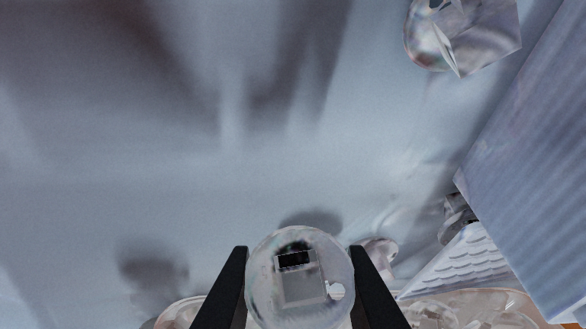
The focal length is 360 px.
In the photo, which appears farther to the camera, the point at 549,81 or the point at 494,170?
the point at 494,170

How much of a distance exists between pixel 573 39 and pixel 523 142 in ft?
0.113

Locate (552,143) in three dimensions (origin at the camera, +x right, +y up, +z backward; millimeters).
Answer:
(81, 7, -113)

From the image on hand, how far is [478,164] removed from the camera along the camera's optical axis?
145mm

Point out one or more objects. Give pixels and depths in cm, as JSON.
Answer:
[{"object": "round housing", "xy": [305, 252], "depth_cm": 10.8}]

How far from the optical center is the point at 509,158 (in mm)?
130

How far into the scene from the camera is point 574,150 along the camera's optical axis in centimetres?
10.6

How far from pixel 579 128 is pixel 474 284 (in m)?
0.153

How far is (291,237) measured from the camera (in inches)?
4.28

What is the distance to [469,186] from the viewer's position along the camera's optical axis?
15.1 cm

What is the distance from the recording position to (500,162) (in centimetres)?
13.4

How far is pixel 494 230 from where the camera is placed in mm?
138

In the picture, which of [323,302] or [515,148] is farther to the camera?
[515,148]

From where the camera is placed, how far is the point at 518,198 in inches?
4.99

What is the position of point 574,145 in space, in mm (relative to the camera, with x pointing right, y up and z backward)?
(82, 5, -106)

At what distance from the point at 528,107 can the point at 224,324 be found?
11.6cm

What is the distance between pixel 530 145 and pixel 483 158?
0.022 metres
